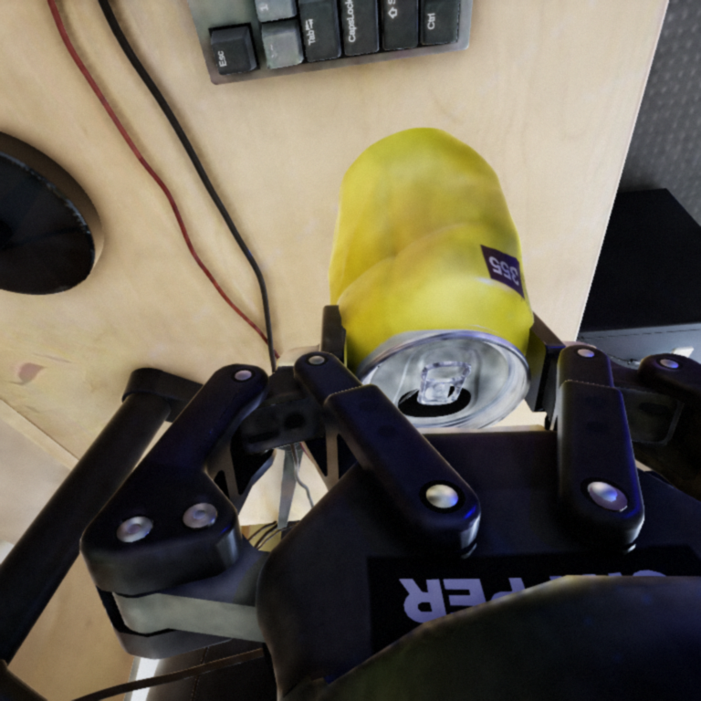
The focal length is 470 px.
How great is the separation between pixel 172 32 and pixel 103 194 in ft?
0.388

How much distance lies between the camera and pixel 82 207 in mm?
306

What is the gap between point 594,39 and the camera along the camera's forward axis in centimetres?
25.3

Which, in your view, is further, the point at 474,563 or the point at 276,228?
the point at 276,228

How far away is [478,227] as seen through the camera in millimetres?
147

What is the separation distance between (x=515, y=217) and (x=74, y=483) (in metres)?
0.387

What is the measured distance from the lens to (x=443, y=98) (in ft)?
0.899

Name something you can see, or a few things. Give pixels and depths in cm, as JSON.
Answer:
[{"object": "black cable", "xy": [138, 65], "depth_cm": 25.2}]

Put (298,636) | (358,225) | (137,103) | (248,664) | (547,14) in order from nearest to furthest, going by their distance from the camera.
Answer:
(298,636) → (358,225) → (547,14) → (137,103) → (248,664)

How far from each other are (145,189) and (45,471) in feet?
1.421

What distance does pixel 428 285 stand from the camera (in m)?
0.129

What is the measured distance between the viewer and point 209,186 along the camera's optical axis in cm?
30.3

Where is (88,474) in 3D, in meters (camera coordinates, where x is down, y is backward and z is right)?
(0.097, -0.367, -0.206)

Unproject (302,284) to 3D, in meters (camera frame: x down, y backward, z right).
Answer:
(-0.054, -0.378, -0.039)

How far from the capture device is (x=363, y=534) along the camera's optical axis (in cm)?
7.5

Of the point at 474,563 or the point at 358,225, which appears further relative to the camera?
the point at 358,225

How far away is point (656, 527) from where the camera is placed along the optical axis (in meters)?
0.075

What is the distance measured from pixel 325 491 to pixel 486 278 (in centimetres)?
58.8
